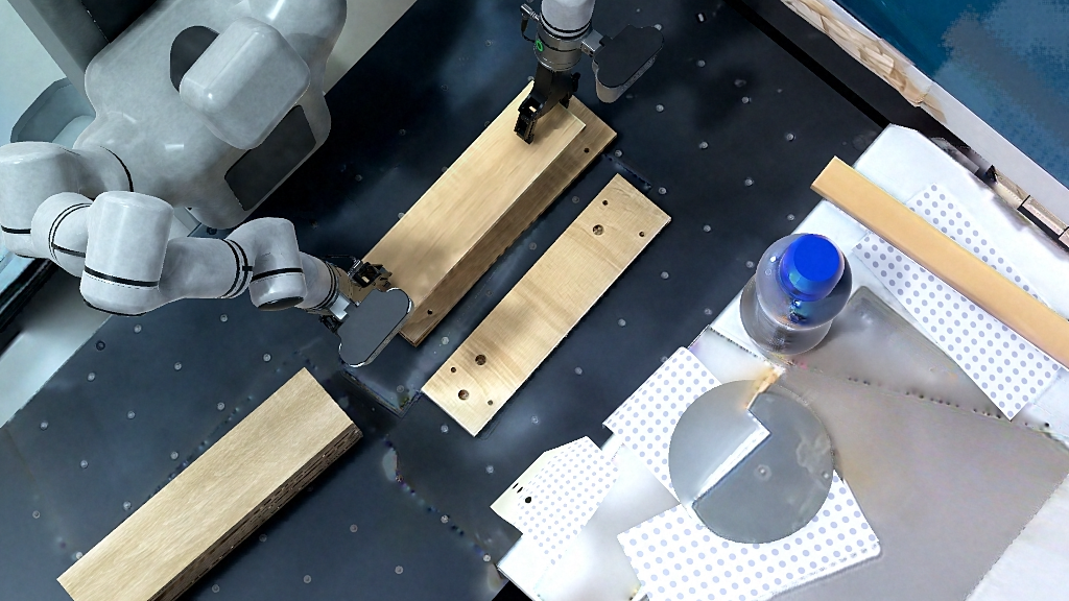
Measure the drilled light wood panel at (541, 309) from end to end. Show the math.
Real span ≈ 37.5 cm
Opposite edges: (447, 414), (644, 195)
Span in pixels = √((644 − 447)² + (414 − 195)²) = 295 px
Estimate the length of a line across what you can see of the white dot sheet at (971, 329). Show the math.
Real span ≈ 25.9 cm
Opposite edges: (880, 238), (1035, 393)
Span in pixels = √((1035 − 880)² + (393 − 238)²) = 219 px
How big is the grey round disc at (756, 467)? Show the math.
Real span ≈ 19.3 cm
Opposite edges: (692, 403), (809, 521)
Span in pixels = √((809 − 692)² + (521 − 403)²) = 166 px
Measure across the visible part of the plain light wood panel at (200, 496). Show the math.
Real span ≈ 9.1 cm
Opposite edges: (180, 473), (230, 530)
Span in pixels = √((230 − 180)² + (530 − 473)²) = 76 px
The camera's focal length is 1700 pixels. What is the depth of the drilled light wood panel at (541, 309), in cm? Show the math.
Distance = focal length × real span / span in pixels = 1700 × 37.5 / 295 = 216.1 cm
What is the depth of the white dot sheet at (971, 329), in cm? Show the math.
Distance = focal length × real span / span in pixels = 1700 × 25.9 / 219 = 201.1 cm
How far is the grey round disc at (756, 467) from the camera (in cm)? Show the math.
Distance = focal length × real span / span in pixels = 1700 × 19.3 / 166 = 197.7 cm
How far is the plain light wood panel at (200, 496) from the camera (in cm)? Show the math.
Distance = focal length × real span / span in pixels = 1700 × 9.1 / 76 = 203.6 cm
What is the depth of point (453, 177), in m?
2.085
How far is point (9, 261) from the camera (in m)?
3.004
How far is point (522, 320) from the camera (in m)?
2.139
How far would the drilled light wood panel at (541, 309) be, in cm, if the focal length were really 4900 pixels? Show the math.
Distance = focal length × real span / span in pixels = 4900 × 37.5 / 295 = 622.9 cm
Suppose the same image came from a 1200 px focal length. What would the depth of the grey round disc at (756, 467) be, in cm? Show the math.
Distance = focal length × real span / span in pixels = 1200 × 19.3 / 166 = 139.5 cm
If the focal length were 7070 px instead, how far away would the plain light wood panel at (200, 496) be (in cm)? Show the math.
Distance = focal length × real span / span in pixels = 7070 × 9.1 / 76 = 846.5 cm
